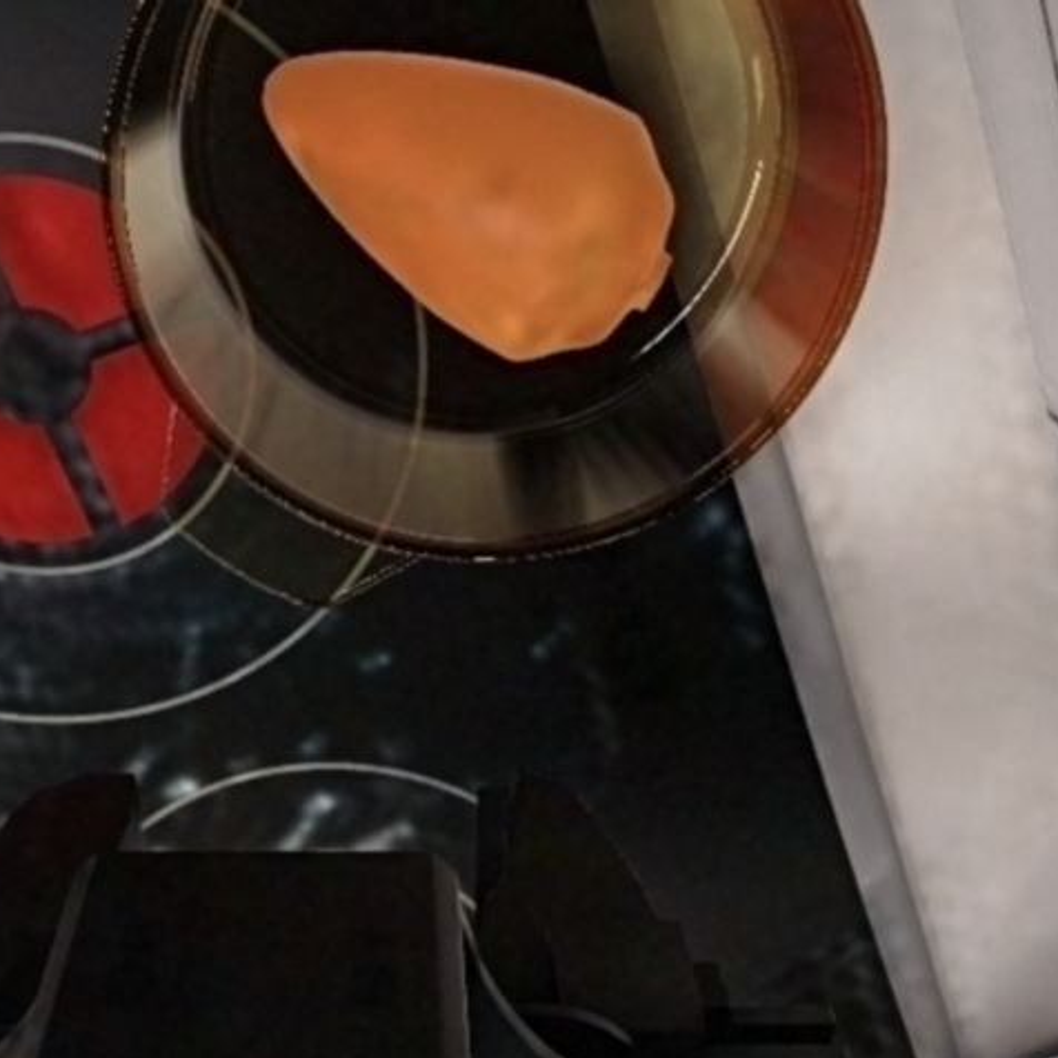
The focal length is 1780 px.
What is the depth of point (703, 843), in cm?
27.2
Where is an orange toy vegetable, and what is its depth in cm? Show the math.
Pixel: (396, 145)
Edge pixels: (282, 63), (657, 289)
Size in pixels = sqrt((657 - 282)^2 + (289 - 63)^2) = 438 px
True size ≈ 5.2 cm
Distance = focal length * true size / size in pixels = 1780 * 5.2 / 438 = 21.1 cm
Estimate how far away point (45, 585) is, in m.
0.254
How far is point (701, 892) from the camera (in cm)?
27.6
